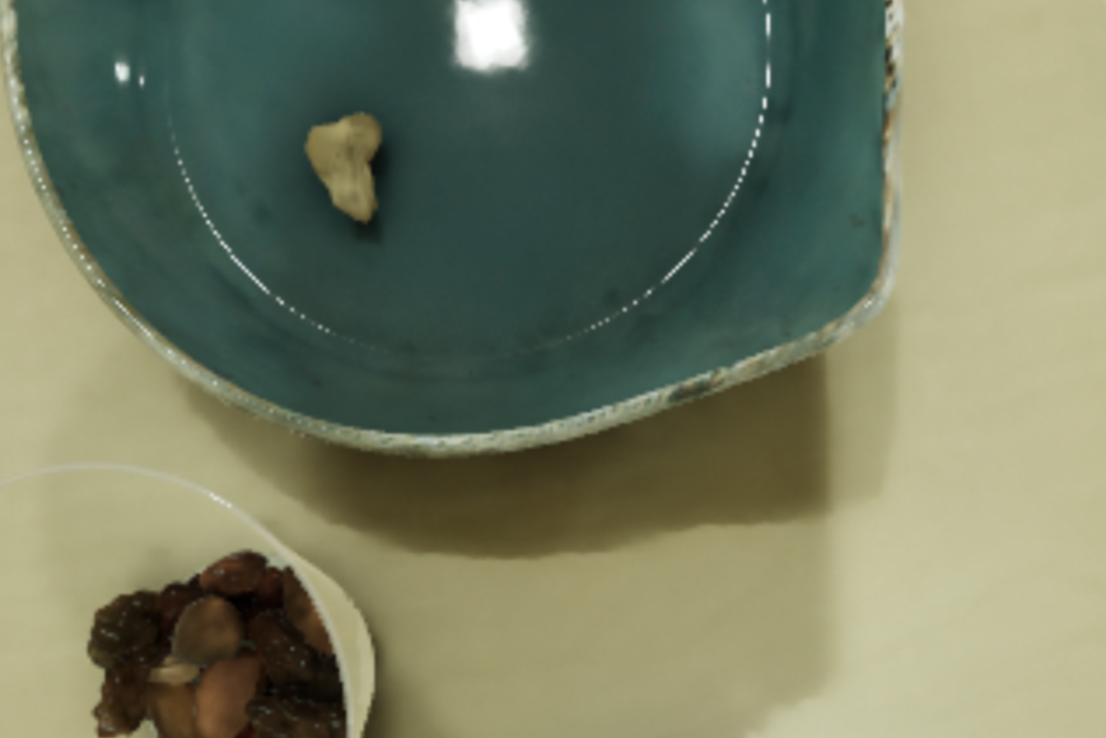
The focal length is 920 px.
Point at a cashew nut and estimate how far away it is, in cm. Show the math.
Pixel: (344, 176)
Edges: (339, 209), (344, 119)
Size in the image = sqrt((344 - 339)**2 + (209 - 119)**2) = 90 px
Physical size ~ 1.9 cm
Distance from the camera = focal length * physical size / size in the image = 920 * 1.9 / 90 = 19.4 cm
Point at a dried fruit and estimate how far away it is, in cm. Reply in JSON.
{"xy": [302, 729], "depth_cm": 19.4}
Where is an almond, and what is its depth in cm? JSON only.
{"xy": [218, 697], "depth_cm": 19.7}
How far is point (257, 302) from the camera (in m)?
0.206
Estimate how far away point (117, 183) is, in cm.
20.0
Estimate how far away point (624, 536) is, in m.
0.215
